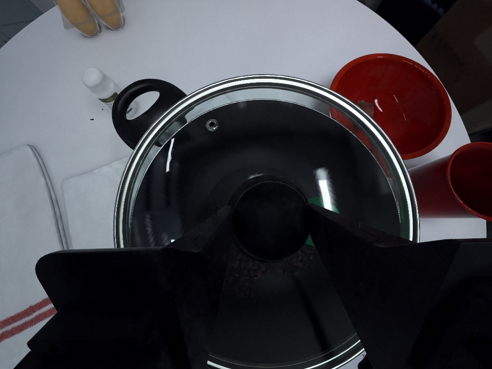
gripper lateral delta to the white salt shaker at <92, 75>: left: 22 cm
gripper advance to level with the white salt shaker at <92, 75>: 18 cm
